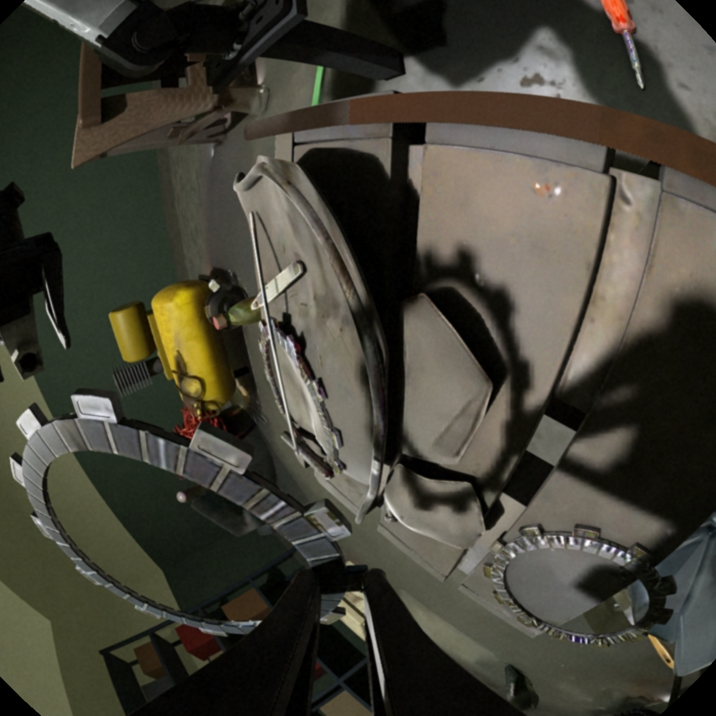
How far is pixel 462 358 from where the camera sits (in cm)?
11.2

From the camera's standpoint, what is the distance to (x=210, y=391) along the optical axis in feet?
3.566

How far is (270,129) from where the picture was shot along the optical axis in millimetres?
154

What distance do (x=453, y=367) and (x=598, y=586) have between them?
0.467 feet

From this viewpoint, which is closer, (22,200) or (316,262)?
(316,262)

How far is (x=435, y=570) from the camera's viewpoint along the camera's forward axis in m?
0.207

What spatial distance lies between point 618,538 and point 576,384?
7.5 centimetres

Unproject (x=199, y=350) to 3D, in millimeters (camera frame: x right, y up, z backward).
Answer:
(-531, 24, -1021)

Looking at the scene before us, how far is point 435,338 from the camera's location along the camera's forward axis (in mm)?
119

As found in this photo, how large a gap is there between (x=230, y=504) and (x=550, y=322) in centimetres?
148.8

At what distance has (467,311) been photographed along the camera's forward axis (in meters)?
0.119

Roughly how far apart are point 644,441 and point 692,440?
1.9 centimetres

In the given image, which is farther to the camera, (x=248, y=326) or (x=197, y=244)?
(x=197, y=244)

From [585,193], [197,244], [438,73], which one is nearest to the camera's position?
[585,193]

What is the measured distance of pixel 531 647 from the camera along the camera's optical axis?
0.618 metres

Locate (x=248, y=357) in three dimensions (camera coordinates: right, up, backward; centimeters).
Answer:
(-44.1, 0.0, -127.7)

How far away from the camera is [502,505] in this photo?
150 millimetres
